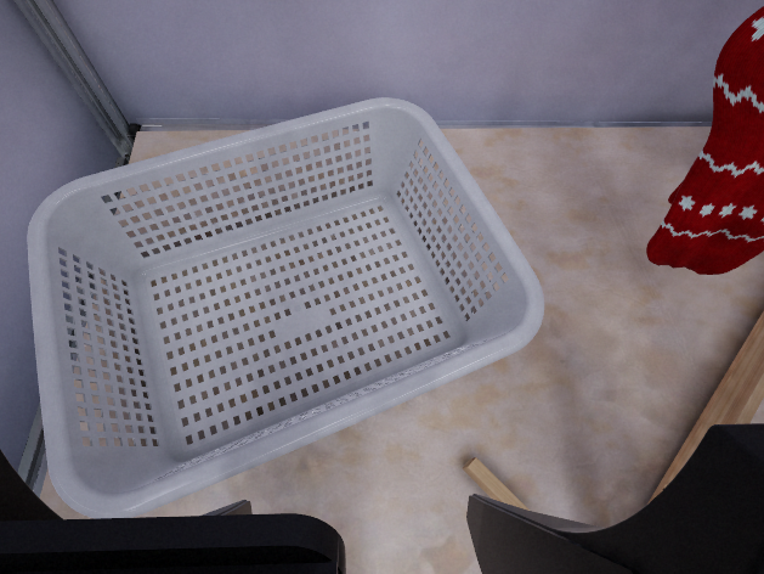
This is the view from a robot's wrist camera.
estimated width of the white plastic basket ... 354 millimeters
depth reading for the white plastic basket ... 296 millimeters
